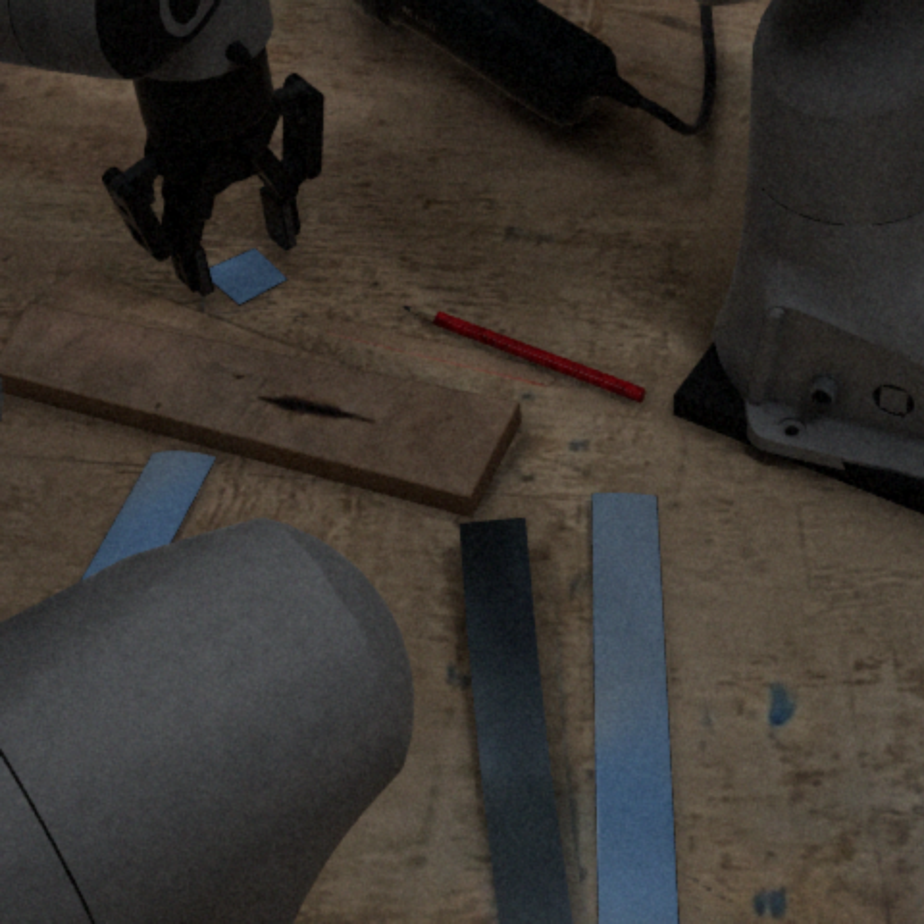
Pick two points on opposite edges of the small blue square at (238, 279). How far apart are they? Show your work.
Actual size ≈ 3.6 cm
Opposite edges: (219, 289), (271, 263)
Size in the image = √((271 − 219)² + (289 − 263)²) = 58 px
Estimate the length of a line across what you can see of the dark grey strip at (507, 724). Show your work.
Actual size ≈ 3.4 cm
Opposite edges: (475, 728), (544, 720)
Size in the image = √((544 − 475)² + (728 − 720)²) = 69 px
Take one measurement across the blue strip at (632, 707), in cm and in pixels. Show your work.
Actual size ≈ 3.7 cm
Opposite edges: (595, 709), (667, 707)
Size in the image = √((667 − 595)² + (709 − 707)²) = 72 px
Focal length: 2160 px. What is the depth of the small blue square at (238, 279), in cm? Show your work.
Distance = focal length × actual size / size in the image = 2160 × 3.6 / 58 = 134.1 cm
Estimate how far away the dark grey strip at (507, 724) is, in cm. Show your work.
Distance = focal length × actual size / size in the image = 2160 × 3.4 / 69 = 106.4 cm
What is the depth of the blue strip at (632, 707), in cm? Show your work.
Distance = focal length × actual size / size in the image = 2160 × 3.7 / 72 = 111.0 cm
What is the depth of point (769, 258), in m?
1.149
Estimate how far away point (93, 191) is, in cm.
136.7
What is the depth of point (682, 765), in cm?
106.9
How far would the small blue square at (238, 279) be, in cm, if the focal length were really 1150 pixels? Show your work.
Distance = focal length × actual size / size in the image = 1150 × 3.6 / 58 = 71.4 cm
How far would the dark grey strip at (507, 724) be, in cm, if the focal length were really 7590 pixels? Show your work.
Distance = focal length × actual size / size in the image = 7590 × 3.4 / 69 = 374.0 cm
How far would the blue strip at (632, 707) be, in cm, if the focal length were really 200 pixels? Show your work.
Distance = focal length × actual size / size in the image = 200 × 3.7 / 72 = 10.3 cm
